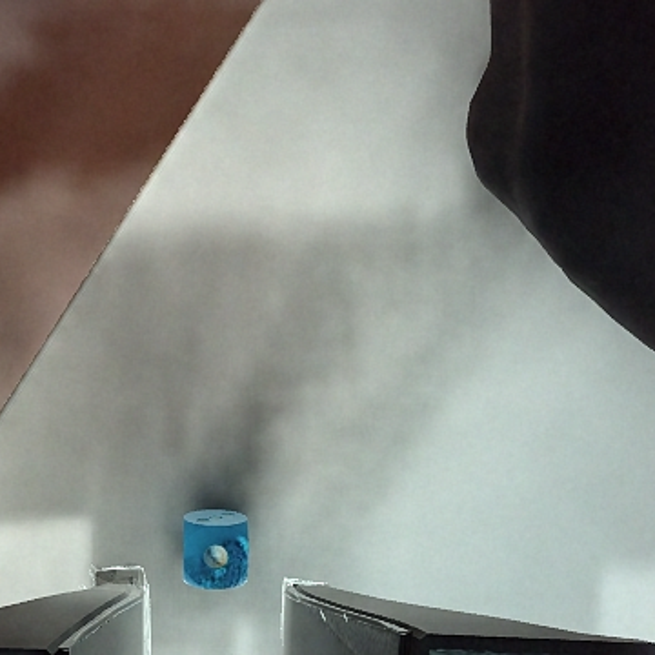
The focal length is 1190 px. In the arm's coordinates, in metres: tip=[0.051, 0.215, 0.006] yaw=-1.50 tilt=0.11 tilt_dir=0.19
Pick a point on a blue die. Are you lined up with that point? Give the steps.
Blue die: pixel (215, 541)
Spot straight below the gripper: (209, 580)
Gap right in the image: about 0.002 m
Gap up in the image: about 0.008 m
Image right, in the arm's axes = (cos(yaw), sin(yaw)) = (cos(-1.50), sin(-1.50)) = (0.071, -0.997)
Image up, in the arm's axes = (-sin(yaw), cos(yaw)) = (0.997, 0.071)
Move = gap right * image right + gap up * image up = 0.002 * (0.071, -0.997) + 0.008 * (0.997, 0.071) = (0.008, -0.001) m
Goal = tip + move = (0.051, 0.215) + (0.008, -0.001) = (0.059, 0.214) m
Length of the move = sqrt(0.008^2 + (-0.001)^2) = 0.008 m
Lined up (within 0.02 m)? 0.008 < 0.02, so yes
